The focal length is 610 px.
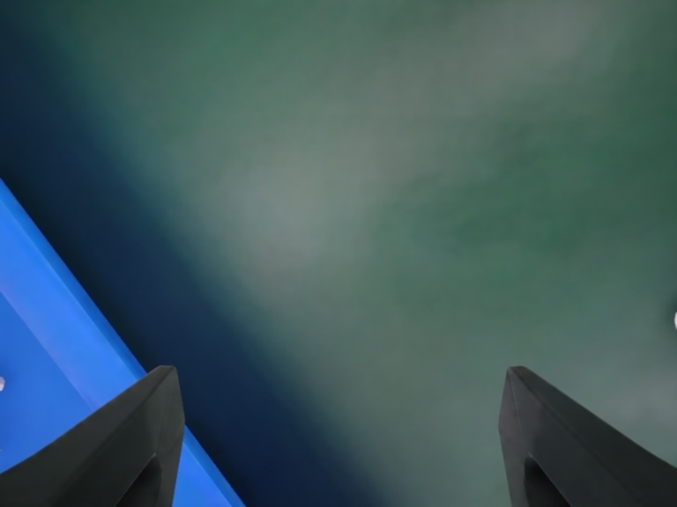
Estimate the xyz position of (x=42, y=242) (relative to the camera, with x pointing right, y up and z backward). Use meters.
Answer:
(-0.076, 0.003, -0.157)

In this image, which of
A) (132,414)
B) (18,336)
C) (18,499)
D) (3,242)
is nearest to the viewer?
(18,499)

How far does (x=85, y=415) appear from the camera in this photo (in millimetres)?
207

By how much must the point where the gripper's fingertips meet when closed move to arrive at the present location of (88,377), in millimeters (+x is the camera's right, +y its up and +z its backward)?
(-67, -8, -55)

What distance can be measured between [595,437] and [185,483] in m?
0.123

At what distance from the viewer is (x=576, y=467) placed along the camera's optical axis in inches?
2.94

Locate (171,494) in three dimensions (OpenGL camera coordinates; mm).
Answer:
(-27, -39, -100)

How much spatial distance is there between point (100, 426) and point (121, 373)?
86mm

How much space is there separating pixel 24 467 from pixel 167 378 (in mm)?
31

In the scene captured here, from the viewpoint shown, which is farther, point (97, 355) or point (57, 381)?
point (57, 381)

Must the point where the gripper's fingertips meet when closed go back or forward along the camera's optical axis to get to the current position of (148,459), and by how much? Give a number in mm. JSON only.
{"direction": "back", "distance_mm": 18}

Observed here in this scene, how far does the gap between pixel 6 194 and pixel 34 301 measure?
28mm

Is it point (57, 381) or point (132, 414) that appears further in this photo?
point (57, 381)

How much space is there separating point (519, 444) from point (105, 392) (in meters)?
0.112

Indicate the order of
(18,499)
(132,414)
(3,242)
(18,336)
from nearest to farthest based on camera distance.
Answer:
(18,499)
(132,414)
(3,242)
(18,336)

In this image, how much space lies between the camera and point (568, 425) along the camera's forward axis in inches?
3.07

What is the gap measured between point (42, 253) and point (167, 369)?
0.075 m

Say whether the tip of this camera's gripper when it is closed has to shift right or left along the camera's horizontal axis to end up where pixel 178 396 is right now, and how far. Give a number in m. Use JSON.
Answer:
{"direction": "left", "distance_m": 0.028}

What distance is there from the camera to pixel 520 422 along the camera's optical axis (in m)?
0.095

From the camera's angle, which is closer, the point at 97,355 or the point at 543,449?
the point at 543,449

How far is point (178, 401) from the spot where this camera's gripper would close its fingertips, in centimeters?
2.8

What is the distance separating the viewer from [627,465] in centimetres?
6.8

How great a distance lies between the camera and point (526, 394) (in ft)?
0.303

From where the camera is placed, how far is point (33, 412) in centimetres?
21.1

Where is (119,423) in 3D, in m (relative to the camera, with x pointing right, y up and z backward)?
(-0.028, -0.022, -0.079)

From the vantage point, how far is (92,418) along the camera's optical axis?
0.080 m

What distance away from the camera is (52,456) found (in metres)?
0.070
